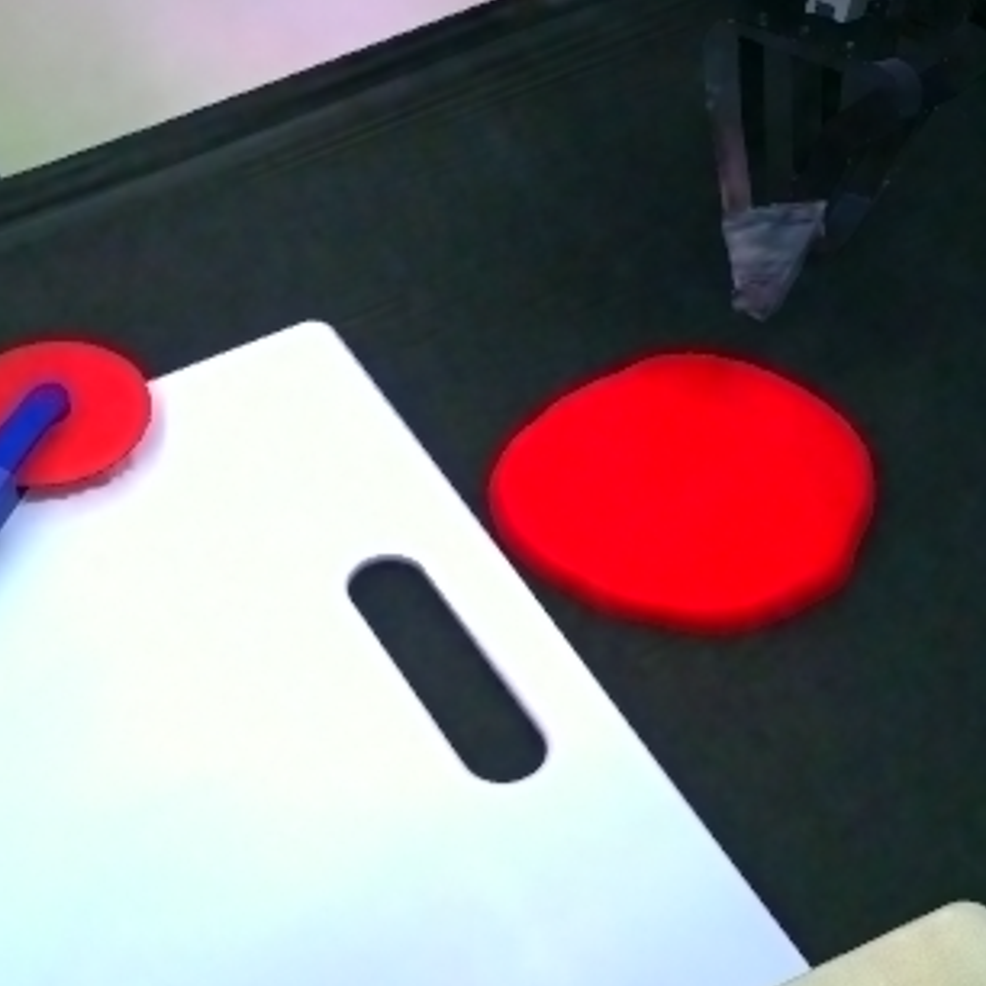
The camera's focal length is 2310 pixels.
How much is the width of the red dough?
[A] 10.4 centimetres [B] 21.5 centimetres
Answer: A
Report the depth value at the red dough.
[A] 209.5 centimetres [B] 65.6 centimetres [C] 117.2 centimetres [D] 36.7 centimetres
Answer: B
